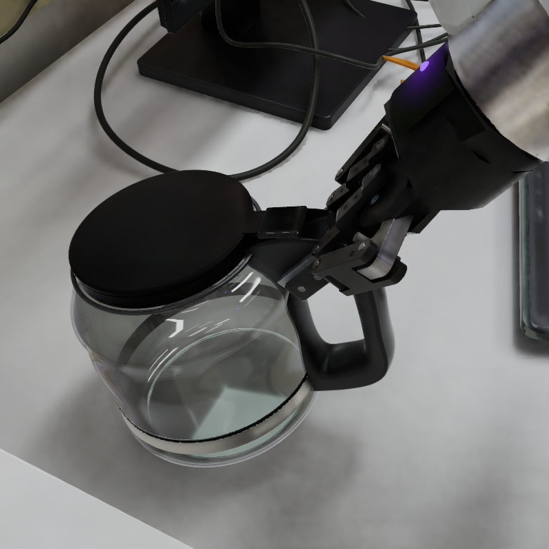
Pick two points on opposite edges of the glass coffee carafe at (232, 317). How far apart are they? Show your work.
True size: about 19.2 cm
Endpoints: (145, 178), (299, 425)
Size in pixels = sqrt((299 - 145)^2 + (425 - 178)^2) = 291 px
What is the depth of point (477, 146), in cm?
39.0
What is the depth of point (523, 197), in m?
0.739
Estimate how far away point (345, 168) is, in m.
0.510
